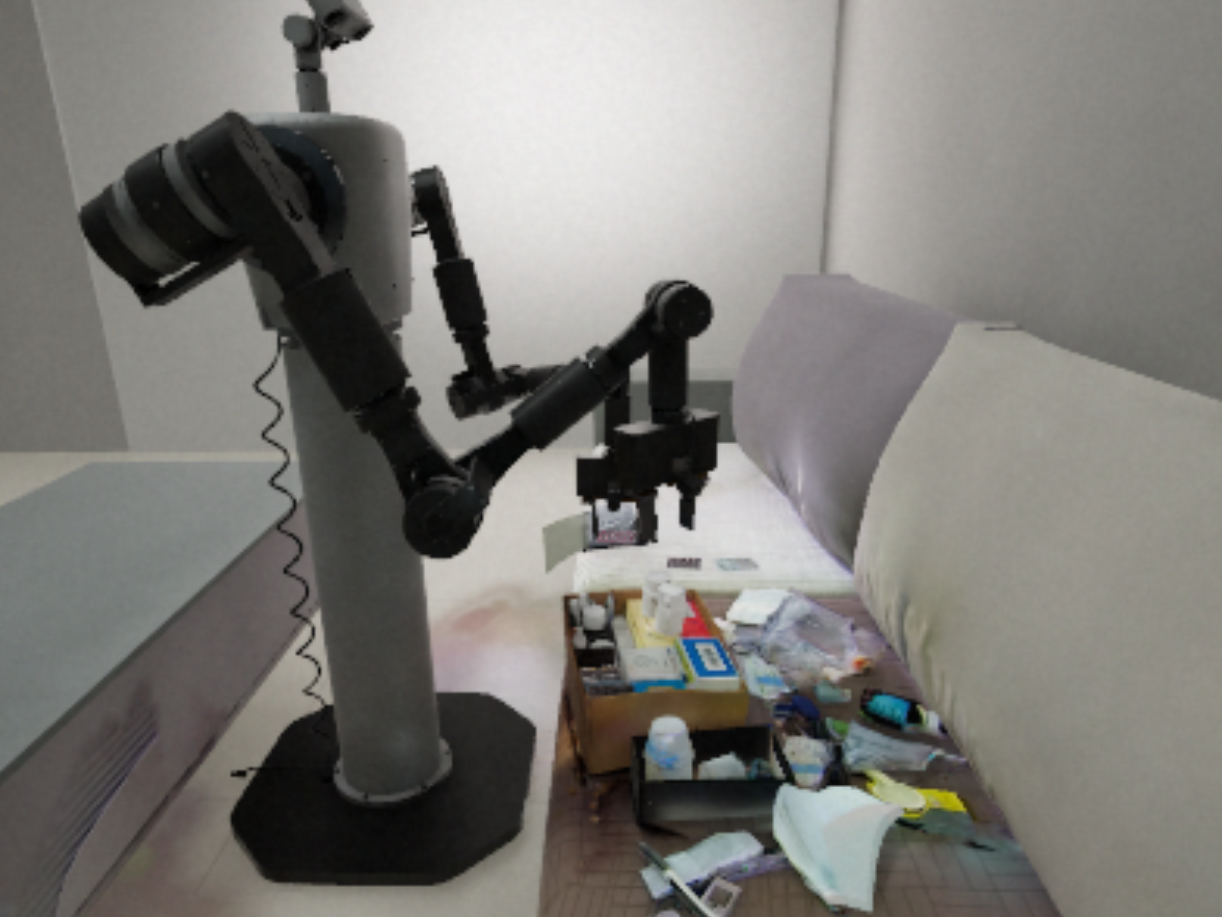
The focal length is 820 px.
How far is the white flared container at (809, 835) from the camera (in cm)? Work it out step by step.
Real size ≈ 10.4 cm
Endpoints: (773, 824), (876, 857)
Size in pixels = √((876 - 773)² + (857 - 824)²) = 108 px
Distance from the camera = focal length × real size / size in pixels = 820 × 10.4 / 108 = 79.0 cm
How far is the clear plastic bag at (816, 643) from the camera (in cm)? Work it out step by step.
Real size ≈ 13.2 cm
Endpoints: (767, 617), (850, 661)
Size in pixels = √((850 - 767)² + (661 - 617)²) = 94 px
Distance from the camera = focal length × real size / size in pixels = 820 × 13.2 / 94 = 115.1 cm
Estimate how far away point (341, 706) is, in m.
1.404
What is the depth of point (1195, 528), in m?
0.659
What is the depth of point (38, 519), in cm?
159.2
